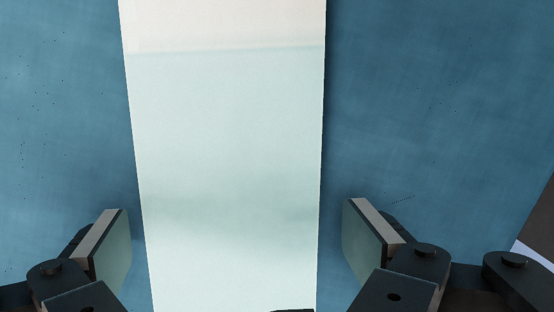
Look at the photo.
In this picture, how far from the camera is the point at (460, 309)? Use cm. Reply in plain English. Somewhere near 10.1 cm.
In this picture, how far from the camera is the point at (437, 300)? Use cm. Reply in plain English. Somewhere near 8.8 cm.
In this picture, how far from the camera is the point at (169, 200)? Use cm. Reply in plain English. Somewhere near 15.0 cm.
In this picture, how far from the camera is the point at (513, 85)? Use cm. Reply in plain English. Somewhere near 15.6 cm.
In this picture, how far from the camera is the point at (453, 156)? Use cm. Reply in plain English. Somewhere near 16.1 cm.
In this picture, how far from the camera is the point at (317, 255)? Use cm. Reply in plain English. Somewhere near 16.4 cm.
